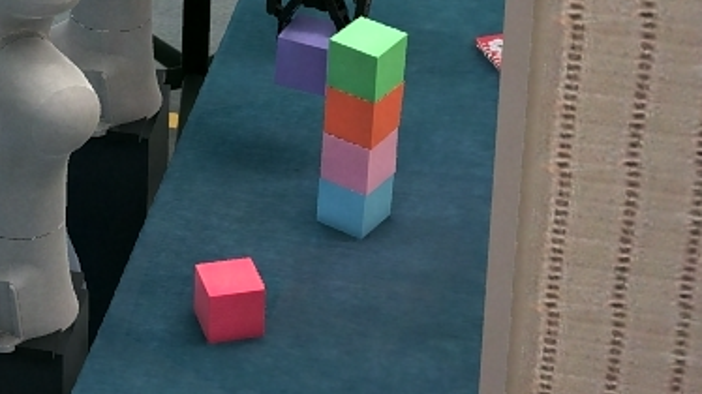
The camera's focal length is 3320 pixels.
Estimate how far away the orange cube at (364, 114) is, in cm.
425.0
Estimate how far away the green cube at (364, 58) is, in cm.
439.9
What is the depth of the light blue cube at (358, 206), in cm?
433.4
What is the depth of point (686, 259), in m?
3.25
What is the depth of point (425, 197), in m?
4.34
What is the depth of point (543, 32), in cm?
316.0
